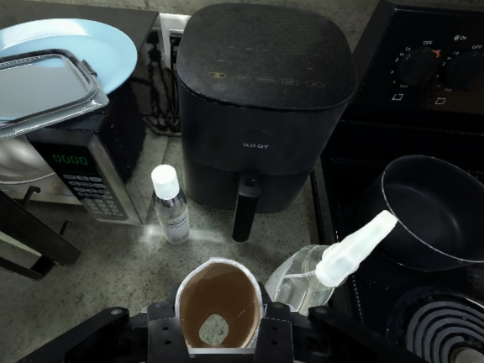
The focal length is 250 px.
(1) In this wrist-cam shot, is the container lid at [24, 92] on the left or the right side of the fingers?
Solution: Left.
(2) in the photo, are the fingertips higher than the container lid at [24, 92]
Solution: No.
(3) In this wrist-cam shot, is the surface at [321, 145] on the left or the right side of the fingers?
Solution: Right.
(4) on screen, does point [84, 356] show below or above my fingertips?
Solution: Below.
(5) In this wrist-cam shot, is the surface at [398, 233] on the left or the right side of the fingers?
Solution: Right.
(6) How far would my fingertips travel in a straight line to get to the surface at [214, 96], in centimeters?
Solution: 23 cm.
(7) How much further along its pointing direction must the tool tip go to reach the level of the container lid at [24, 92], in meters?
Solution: 0.12 m.
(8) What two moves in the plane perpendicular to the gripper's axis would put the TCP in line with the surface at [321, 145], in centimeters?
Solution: 16 cm right, 15 cm up.
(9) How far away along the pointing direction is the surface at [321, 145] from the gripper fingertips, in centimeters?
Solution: 20 cm.
